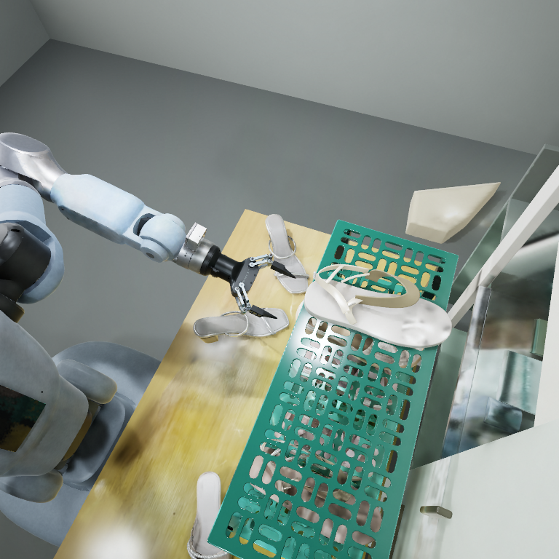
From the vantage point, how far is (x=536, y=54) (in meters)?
1.648

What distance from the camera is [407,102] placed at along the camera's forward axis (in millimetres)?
2040

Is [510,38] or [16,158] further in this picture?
[510,38]

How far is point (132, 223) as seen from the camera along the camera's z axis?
891 mm

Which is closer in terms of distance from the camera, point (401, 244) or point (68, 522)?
point (401, 244)

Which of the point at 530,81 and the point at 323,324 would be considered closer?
the point at 323,324

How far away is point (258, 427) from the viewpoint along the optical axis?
0.675m

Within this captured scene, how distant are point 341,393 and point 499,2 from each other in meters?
1.523

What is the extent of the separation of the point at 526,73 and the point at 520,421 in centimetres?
151.3

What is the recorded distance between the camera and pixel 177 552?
988 millimetres

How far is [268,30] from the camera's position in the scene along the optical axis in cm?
200.3

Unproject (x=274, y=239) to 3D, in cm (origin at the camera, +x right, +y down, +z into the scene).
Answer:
(-1.5, -12.2, 131.6)

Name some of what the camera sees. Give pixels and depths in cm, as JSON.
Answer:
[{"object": "grey heeled sandal", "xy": [211, 332], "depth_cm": 116.7}, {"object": "green shoe rack", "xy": [244, 502], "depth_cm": 79.6}]

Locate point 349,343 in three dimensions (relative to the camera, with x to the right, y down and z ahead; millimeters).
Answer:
(122, 110, 739)

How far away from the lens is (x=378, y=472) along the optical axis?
641 millimetres

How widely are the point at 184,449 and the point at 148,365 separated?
0.342 m

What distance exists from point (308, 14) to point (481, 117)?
35.64 inches

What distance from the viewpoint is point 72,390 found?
31.44 inches
